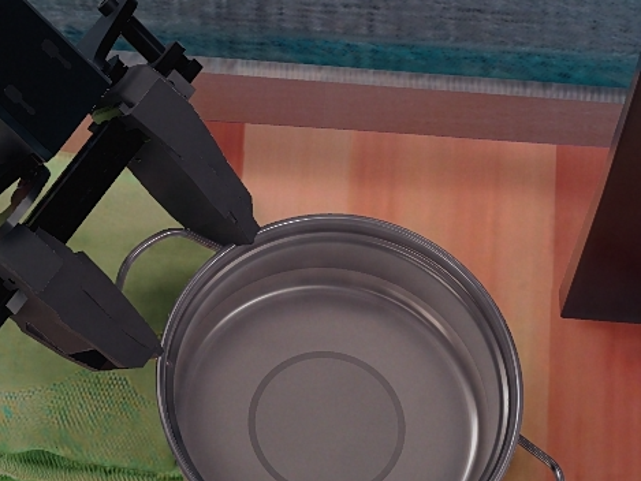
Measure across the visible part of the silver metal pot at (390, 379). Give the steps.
Physical size ≈ 9.8 cm
Endpoints: (156, 379), (523, 379)
Size in pixels = 523 - 156 = 367 px
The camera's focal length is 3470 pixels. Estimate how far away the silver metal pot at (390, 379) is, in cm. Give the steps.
Distance from the camera = focal length * physical size / size in pixels = 3470 * 9.8 / 367 = 92.7 cm
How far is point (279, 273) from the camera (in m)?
0.955
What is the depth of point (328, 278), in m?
0.959
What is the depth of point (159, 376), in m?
0.914
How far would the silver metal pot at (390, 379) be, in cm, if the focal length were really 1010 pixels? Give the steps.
Distance from the camera = focal length * physical size / size in pixels = 1010 * 9.8 / 367 = 27.0 cm
